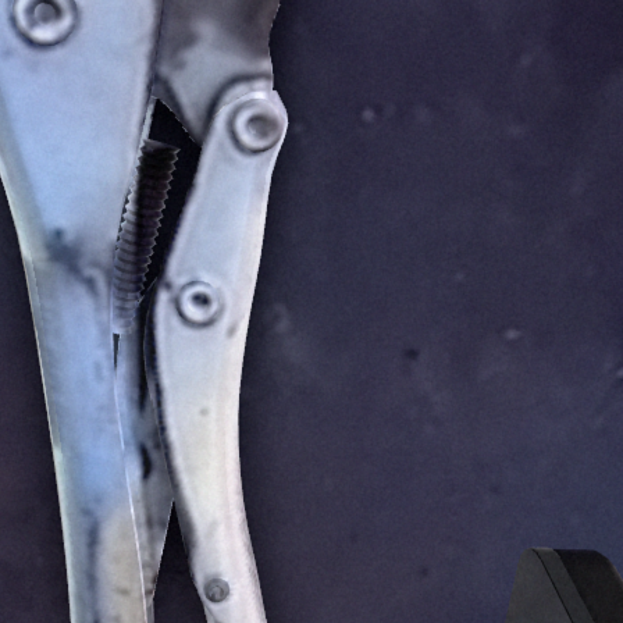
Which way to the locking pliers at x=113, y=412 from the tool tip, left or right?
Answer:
left
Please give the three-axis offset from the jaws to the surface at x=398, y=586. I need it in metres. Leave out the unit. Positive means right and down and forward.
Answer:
0.040, 0.063, 0.062
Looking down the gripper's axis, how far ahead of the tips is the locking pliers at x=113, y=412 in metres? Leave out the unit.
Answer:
0.057
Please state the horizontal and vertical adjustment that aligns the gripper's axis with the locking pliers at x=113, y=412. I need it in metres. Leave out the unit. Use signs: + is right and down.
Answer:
-0.016, 0.016
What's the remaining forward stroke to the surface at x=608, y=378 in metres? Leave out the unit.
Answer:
0.072
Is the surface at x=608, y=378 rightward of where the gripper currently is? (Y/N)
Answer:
Y.
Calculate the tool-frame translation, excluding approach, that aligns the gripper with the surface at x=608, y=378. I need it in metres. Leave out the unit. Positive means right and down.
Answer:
0.079, 0.018
